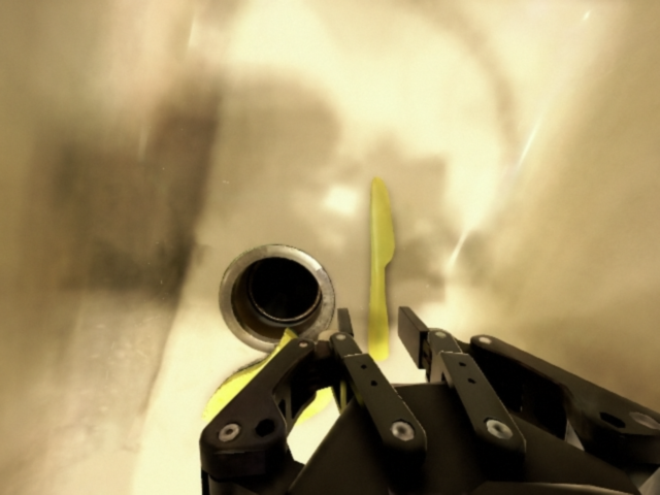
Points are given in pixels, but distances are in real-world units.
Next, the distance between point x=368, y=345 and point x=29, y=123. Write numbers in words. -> thirty centimetres
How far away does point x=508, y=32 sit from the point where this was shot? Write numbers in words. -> eighteen centimetres
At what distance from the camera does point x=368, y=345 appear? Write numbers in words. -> twenty-three centimetres
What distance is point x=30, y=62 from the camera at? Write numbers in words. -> fourteen centimetres
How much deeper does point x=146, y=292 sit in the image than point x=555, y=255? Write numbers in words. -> six centimetres
